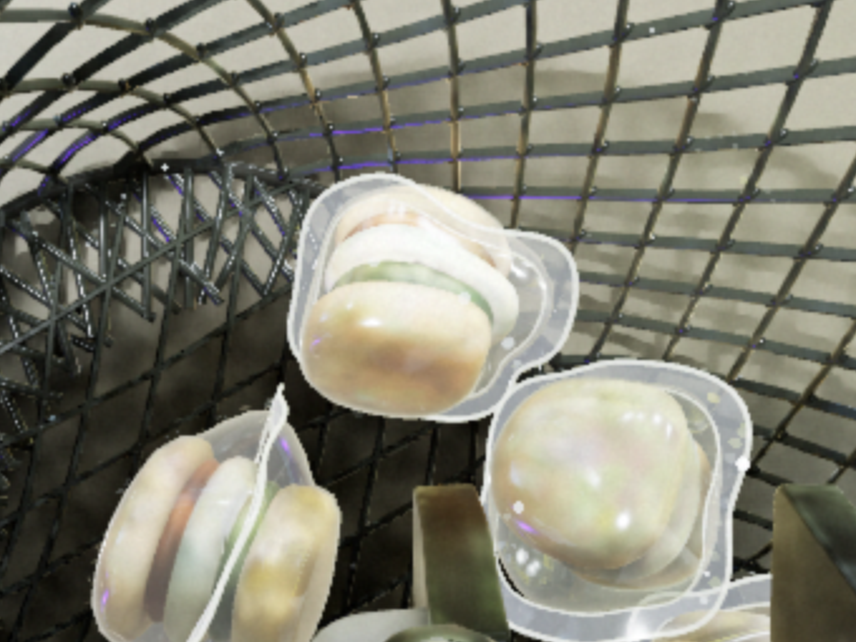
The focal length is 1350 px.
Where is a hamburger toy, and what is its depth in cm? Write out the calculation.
Location: (378, 265)
Edges: (295, 284), (573, 323)
Size in pixels = √((573 − 295)² + (323 − 284)²) = 281 px
Actual size ≈ 3.8 cm
Distance = focal length × actual size ÷ size in pixels = 1350 × 3.8 ÷ 281 = 18.3 cm
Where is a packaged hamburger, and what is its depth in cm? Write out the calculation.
Location: (197, 540)
Edges: (115, 508), (337, 539)
Size in pixels = √((337 − 115)² + (539 − 508)²) = 224 px
Actual size ≈ 2.8 cm
Distance = focal length × actual size ÷ size in pixels = 1350 × 2.8 ÷ 224 = 16.9 cm
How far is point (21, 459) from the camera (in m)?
0.183
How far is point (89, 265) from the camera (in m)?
0.192
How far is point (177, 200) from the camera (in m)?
0.196
